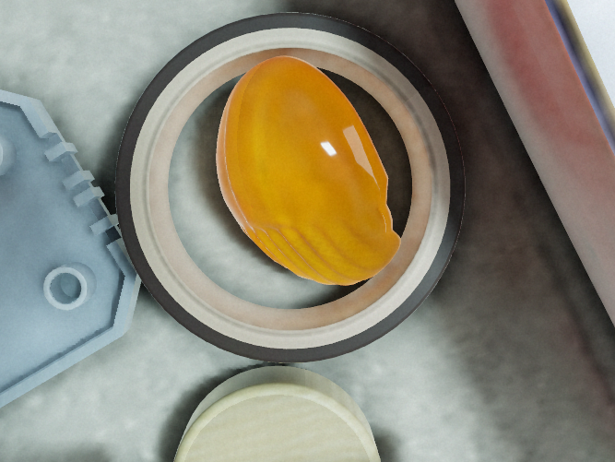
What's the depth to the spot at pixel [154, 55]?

12.4 centimetres

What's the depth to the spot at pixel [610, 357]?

12.8 centimetres

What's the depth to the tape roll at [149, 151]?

10.7 centimetres

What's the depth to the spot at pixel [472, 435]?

12.9 centimetres

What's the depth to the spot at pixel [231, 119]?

10.5 centimetres

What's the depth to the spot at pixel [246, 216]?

10.8 centimetres

